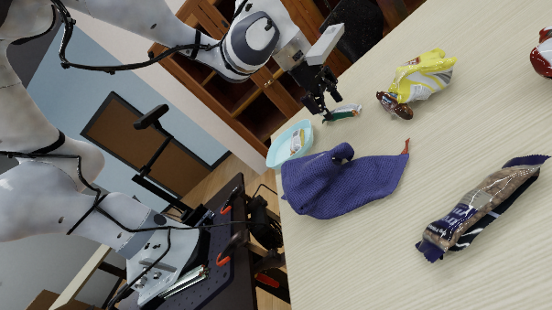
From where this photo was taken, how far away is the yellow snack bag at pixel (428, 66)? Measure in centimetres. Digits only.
36.8
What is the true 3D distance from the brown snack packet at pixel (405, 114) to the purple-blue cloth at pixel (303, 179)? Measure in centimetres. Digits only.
24.1
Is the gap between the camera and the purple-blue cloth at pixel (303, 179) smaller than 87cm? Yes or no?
yes
